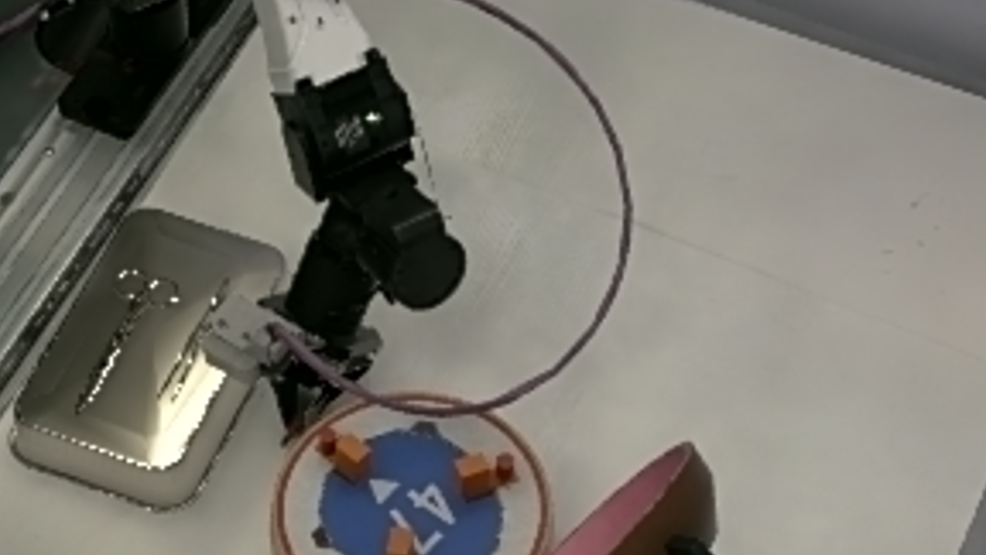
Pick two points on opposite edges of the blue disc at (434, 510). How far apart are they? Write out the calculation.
Real size: about 12.0 cm
Edge pixels: (321, 495), (500, 520)
Size in the image = sqrt((500 - 321)^2 + (520 - 495)^2) = 181 px
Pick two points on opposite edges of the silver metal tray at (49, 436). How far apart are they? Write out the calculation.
Real size: about 23.2 cm
Edge pixels: (88, 489), (218, 229)
Size in the image = sqrt((218 - 88)^2 + (489 - 229)^2) = 291 px
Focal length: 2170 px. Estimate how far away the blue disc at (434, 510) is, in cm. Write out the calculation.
Depth = focal length * real size / size in the image = 2170 * 12.0 / 181 = 143.9 cm
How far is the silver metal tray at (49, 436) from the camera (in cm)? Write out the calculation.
Depth = focal length * real size / size in the image = 2170 * 23.2 / 291 = 173.0 cm
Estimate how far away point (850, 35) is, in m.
1.843
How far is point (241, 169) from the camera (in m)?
1.780
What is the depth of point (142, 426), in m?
1.605
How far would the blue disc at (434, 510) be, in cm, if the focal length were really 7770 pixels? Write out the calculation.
Depth = focal length * real size / size in the image = 7770 * 12.0 / 181 = 515.1 cm
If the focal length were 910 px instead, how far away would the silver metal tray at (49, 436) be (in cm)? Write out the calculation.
Depth = focal length * real size / size in the image = 910 * 23.2 / 291 = 72.5 cm
